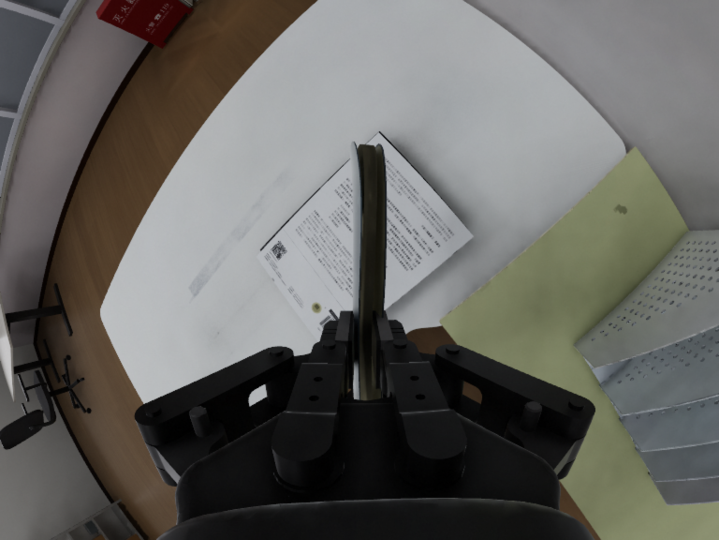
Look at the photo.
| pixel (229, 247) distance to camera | 22.0 in |
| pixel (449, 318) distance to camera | 16.8 in |
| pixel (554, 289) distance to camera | 14.9 in |
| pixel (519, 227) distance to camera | 15.8 in |
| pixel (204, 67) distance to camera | 57.1 in |
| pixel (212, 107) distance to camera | 56.4 in |
